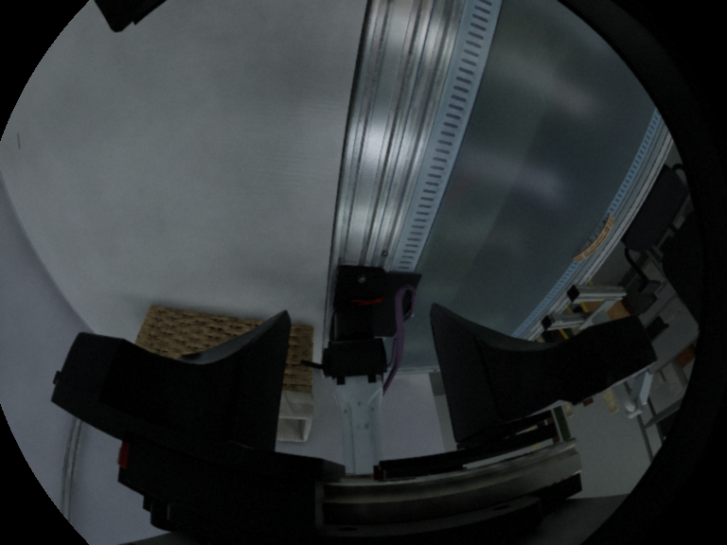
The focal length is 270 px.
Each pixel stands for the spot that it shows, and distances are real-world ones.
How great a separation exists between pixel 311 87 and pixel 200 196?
18.7 cm

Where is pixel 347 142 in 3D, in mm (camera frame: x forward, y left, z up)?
(258, 16, 137)

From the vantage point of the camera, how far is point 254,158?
25.8 cm

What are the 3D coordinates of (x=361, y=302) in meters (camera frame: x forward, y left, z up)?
(0.428, 0.004, -0.048)

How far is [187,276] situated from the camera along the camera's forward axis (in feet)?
1.22

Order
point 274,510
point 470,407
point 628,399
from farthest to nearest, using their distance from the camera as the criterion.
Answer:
1. point 628,399
2. point 470,407
3. point 274,510

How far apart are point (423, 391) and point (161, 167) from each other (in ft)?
2.49

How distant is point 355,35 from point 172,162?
24.4cm

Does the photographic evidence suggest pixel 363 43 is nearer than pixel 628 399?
Yes

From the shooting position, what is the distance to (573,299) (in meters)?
0.48

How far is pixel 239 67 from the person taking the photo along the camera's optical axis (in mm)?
185

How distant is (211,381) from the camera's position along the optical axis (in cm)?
6.6

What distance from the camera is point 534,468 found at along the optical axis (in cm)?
2.7

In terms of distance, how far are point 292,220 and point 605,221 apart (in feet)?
1.77

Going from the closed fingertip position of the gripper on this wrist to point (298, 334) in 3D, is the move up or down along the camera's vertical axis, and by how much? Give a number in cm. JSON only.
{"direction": "down", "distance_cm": 9.3}

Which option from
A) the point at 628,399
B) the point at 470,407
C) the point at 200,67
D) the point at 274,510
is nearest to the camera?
the point at 274,510

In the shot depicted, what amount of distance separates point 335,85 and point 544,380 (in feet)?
0.90

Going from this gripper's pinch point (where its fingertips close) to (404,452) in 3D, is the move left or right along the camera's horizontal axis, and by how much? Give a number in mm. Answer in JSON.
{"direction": "right", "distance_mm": 106}

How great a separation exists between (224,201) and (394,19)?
10.88 inches

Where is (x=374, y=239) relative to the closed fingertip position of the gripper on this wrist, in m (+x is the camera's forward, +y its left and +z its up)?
(0.212, -0.018, 0.063)

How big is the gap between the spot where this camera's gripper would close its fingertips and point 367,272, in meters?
0.24

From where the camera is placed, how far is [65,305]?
392 millimetres

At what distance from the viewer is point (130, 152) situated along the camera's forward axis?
0.21 m

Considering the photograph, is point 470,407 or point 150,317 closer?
point 470,407

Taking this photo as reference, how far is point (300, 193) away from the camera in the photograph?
29.7cm

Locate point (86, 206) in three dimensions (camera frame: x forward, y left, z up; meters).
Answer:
(0.243, 0.431, 0.102)
